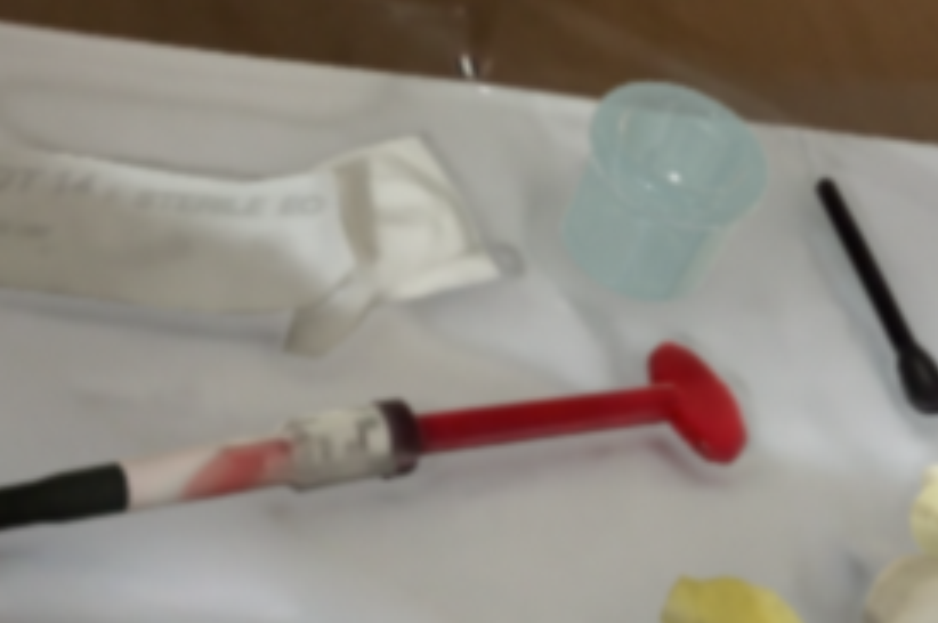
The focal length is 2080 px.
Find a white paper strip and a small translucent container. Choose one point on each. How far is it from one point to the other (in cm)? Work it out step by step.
White paper strip: at (248, 268), depth: about 36.5 cm
Small translucent container: at (638, 169), depth: about 38.7 cm
Gap across the image: about 7.0 cm
Depth gap = 38.7 - 36.5 = 2.2 cm
Distance = sqrt(gap across the image^2 + depth gap^2) = sqrt(7.0^2 + 2.2^2) = 7.3 cm
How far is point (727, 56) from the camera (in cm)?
48.2
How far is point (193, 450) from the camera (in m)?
0.33
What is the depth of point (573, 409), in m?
0.36
